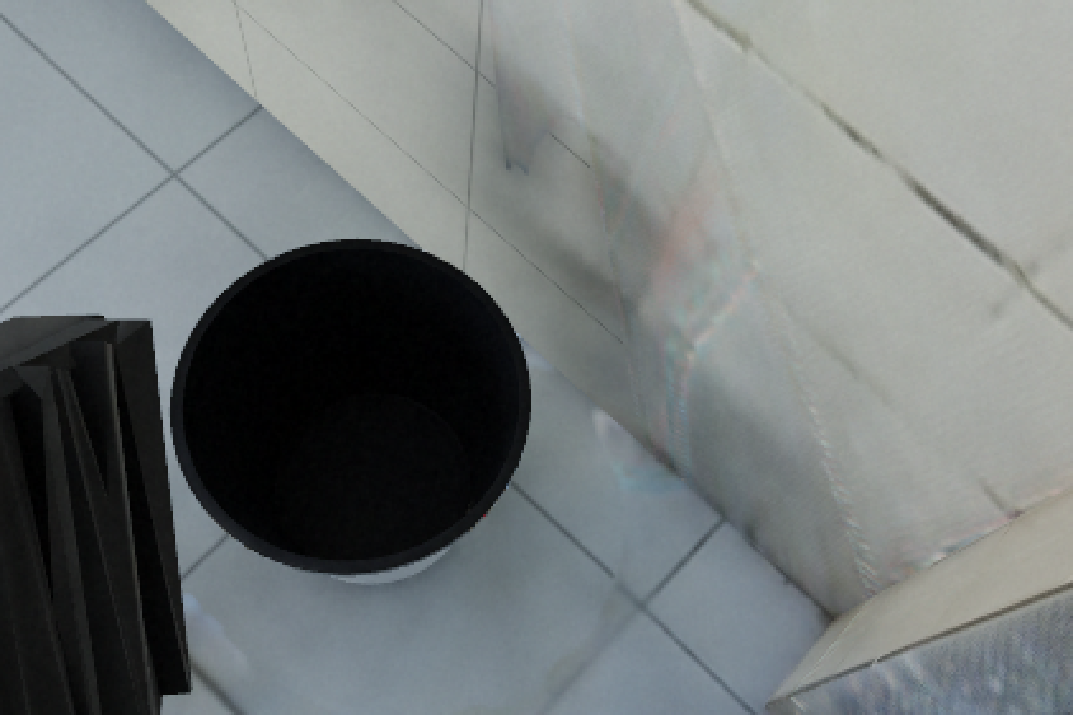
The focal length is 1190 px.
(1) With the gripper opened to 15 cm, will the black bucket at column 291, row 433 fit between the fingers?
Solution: no
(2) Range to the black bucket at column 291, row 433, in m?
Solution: around 1.313 m
